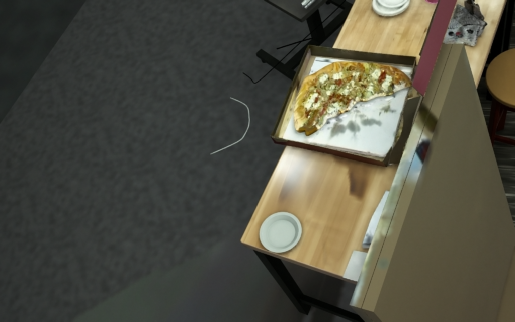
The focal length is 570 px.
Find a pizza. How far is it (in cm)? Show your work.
Pixel: (349, 84)
Opposite edges: (293, 112), (390, 65)
Apparent span = sqrt((390 - 293)^2 + (112 - 65)^2) = 108 px
Real span: about 41.7 cm
Depth = focal length * real span / apparent span = 570 * 41.7 / 108 = 220.1 cm
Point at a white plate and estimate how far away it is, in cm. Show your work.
Pixel: (285, 226)
Opposite edges: (259, 232), (301, 232)
Apparent span = 301 - 259 = 42 px
Real span: about 15.2 cm
Depth = focal length * real span / apparent span = 570 * 15.2 / 42 = 206.3 cm
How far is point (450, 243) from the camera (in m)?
1.881
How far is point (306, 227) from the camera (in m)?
2.018
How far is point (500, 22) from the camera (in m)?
2.624
